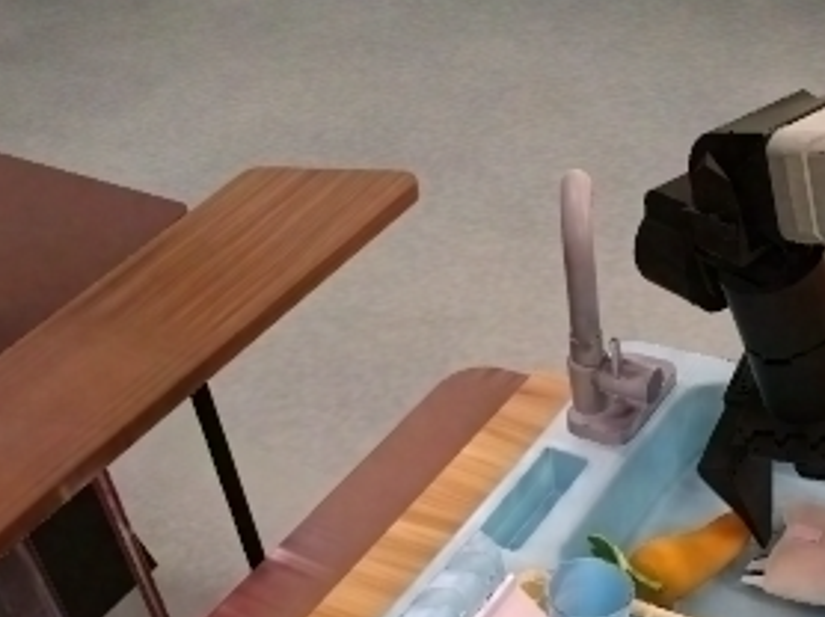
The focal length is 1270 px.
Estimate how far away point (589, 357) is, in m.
0.820
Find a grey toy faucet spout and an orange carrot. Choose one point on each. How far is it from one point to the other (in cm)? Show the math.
Grey toy faucet spout: pixel (586, 268), depth ≈ 77.9 cm
Orange carrot: pixel (660, 585), depth ≈ 75.4 cm
Offset in the image plane ≈ 19.7 cm
Depth offset = 77.9 - 75.4 = 2.5 cm
Distance = √(offset in the image plane² + depth offset²) = √(19.7² + 2.5²) = 19.9 cm
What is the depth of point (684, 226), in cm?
70.4
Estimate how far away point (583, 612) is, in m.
0.732
